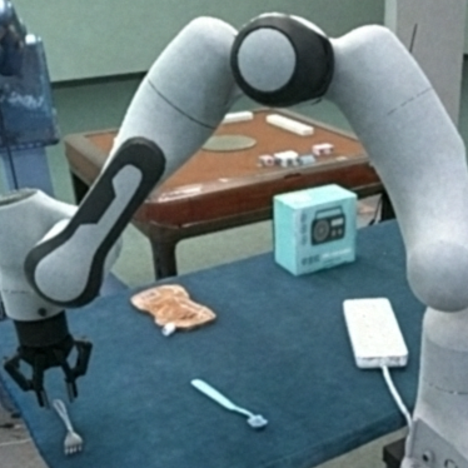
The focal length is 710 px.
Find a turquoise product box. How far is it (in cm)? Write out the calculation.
Location: (313, 214)
Edge pixels: (274, 230), (356, 230)
Span in pixels = 356 − 274 = 82 px
True span ≈ 19.8 cm
Distance from the camera = focal length × true span / span in pixels = 710 × 19.8 / 82 = 171.4 cm
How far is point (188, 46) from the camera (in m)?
0.87
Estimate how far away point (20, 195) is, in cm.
97.9
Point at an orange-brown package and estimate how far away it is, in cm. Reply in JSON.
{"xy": [179, 309], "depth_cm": 149.9}
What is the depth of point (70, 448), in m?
1.11
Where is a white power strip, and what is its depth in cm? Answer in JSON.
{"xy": [374, 337], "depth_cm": 136.6}
